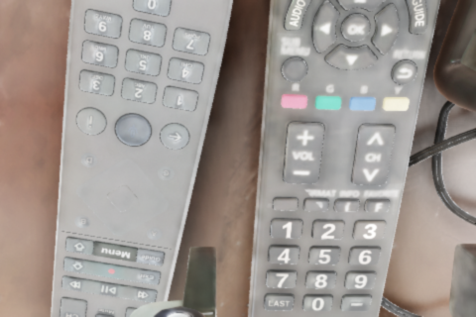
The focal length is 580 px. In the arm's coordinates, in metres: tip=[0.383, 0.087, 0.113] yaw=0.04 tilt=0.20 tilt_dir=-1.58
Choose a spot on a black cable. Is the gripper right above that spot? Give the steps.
Black cable: at (458, 140)
Where the gripper would land: (312, 208)
Gap right in the picture ~ 0.053 m
Gap up in the picture ~ 0.018 m
Picture right, in the arm's axes = (cos(yaw), sin(yaw)) = (cos(0.04), sin(0.04)) = (0.999, 0.040)
Picture up, in the arm's axes = (-sin(yaw), cos(yaw)) = (-0.040, 0.999)
Move = gap right * picture right + gap up * picture up = 0.053 * (0.999, 0.040) + 0.018 * (-0.040, 0.999) = (0.052, 0.020) m
Target = tip + move = (0.383, 0.087) + (0.052, 0.020) = (0.435, 0.107) m
Length of the move = sqrt(0.052**2 + 0.020**2) = 0.056 m
Lined up (within 0.02 m)? 0.056 >= 0.02, so no
